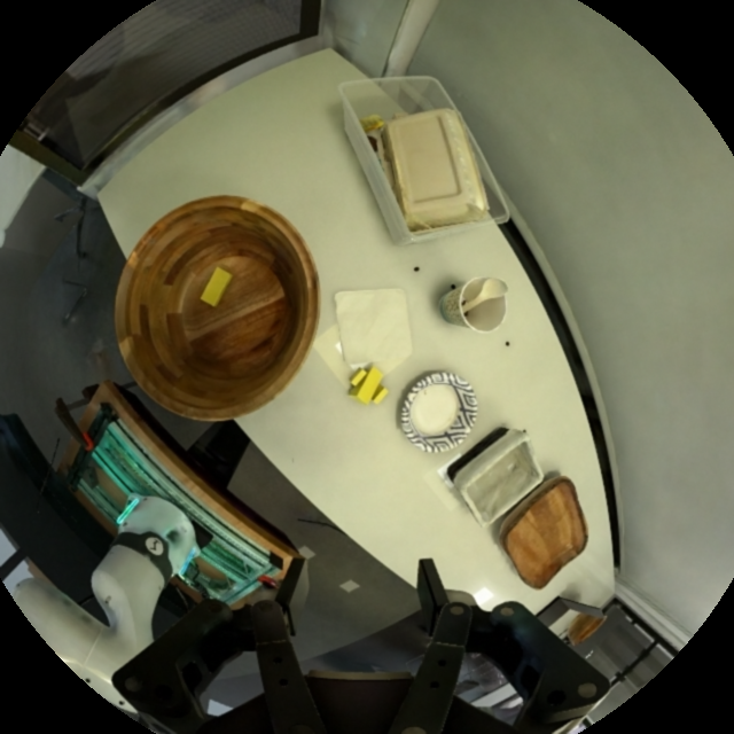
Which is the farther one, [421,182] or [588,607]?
[588,607]

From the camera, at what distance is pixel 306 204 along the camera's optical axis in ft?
1.512

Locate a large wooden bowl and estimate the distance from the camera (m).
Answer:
(166, 265), 0.363 m

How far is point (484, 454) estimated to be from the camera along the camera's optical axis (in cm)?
52.1

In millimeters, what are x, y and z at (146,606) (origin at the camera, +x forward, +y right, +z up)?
(229, -318, -344)

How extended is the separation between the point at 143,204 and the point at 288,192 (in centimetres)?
31.0

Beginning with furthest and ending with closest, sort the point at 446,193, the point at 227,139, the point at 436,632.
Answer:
the point at 227,139
the point at 446,193
the point at 436,632

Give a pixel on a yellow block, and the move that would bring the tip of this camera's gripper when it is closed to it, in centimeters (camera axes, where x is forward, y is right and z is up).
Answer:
(213, 297), offset (30.1, -25.0, 22.0)

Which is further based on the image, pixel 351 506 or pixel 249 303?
pixel 351 506

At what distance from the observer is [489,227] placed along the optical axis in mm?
521

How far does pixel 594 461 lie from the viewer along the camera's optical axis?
0.673m

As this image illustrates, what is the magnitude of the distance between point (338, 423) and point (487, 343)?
0.332 meters

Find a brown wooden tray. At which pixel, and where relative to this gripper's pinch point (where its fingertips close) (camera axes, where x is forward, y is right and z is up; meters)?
(562, 526), offset (0.549, 0.617, -0.397)

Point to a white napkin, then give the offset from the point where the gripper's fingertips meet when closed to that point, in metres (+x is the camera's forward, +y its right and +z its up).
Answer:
(364, 333), offset (0.382, -0.003, 0.165)

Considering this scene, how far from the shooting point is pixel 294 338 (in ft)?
1.394

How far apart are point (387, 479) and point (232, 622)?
1.671 feet

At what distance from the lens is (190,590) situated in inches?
20.08

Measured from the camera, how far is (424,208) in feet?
1.281

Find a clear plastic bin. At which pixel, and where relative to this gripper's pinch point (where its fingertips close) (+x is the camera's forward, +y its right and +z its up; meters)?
(366, 99), offset (0.254, 0.001, 0.602)

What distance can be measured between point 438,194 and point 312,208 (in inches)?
8.81

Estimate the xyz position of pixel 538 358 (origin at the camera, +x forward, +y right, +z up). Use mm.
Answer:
(579, 386, 19)

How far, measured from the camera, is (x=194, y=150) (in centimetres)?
40.1
